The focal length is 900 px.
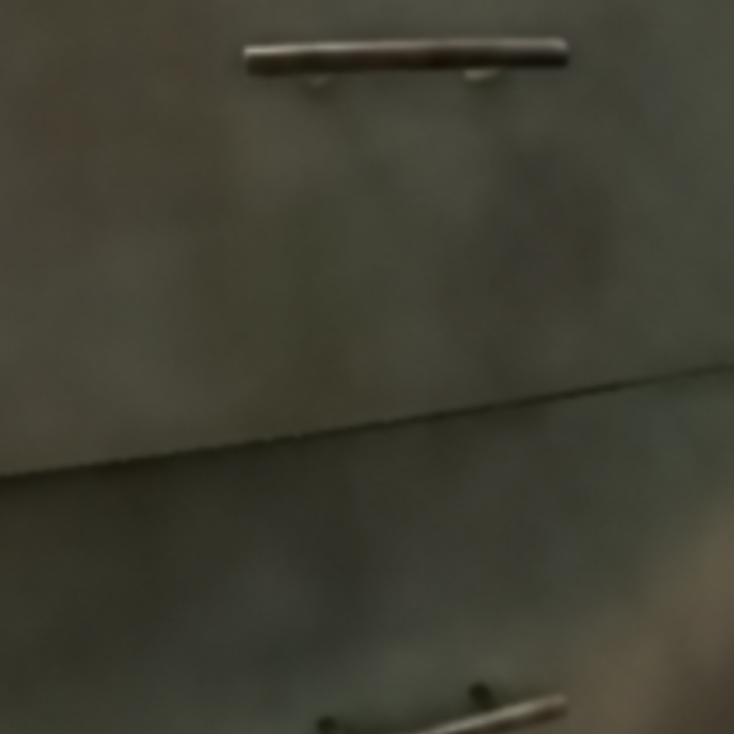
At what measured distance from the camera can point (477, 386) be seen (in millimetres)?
400

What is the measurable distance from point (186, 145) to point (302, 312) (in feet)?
0.273

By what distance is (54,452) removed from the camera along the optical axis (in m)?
0.355

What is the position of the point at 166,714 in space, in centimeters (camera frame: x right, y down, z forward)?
(-9.5, 16.2, 39.5)

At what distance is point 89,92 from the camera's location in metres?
0.329

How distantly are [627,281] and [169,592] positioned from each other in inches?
9.94

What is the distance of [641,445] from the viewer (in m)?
0.430

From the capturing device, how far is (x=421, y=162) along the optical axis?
14.60 inches

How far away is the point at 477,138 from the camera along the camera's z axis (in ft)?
1.230

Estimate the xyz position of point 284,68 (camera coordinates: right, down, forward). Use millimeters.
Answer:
(-31, -107, 313)

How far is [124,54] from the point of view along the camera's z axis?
1.080 feet

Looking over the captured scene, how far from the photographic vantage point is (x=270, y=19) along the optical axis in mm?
341

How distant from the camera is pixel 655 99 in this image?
0.394 metres

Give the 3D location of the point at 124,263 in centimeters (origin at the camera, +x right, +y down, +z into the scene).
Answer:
(-9.6, -4.0, 34.7)
